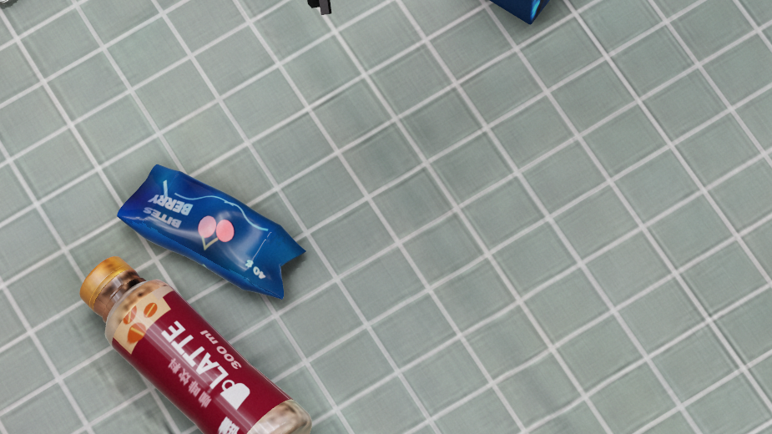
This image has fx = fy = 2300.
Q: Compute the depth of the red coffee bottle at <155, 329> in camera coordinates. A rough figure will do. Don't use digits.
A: one hundred forty-six centimetres
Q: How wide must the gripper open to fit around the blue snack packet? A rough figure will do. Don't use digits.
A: five centimetres
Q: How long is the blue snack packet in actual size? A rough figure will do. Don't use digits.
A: eleven centimetres
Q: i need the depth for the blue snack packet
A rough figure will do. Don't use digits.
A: one hundred fifty centimetres
